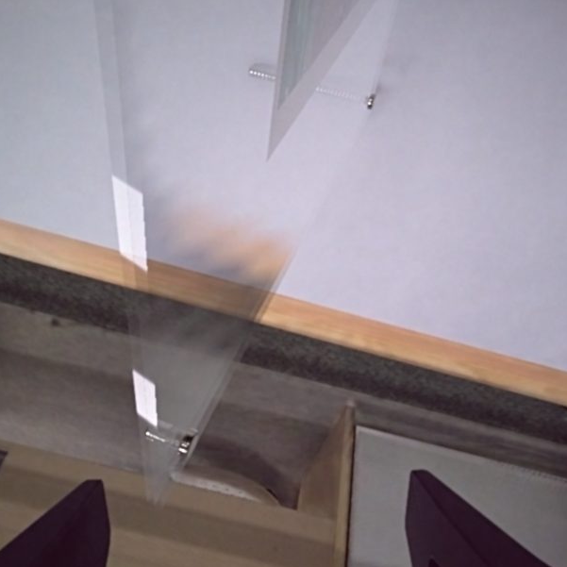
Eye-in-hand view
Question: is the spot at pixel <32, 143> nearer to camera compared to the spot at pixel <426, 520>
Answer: No

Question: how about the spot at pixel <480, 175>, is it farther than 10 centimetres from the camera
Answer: Yes

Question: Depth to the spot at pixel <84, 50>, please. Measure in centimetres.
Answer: I'd estimate 32.5 centimetres.

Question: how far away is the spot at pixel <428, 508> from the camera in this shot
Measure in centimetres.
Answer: Somewhere near 9.2 centimetres.

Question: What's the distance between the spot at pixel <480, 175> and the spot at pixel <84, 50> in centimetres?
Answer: About 24.0 centimetres.

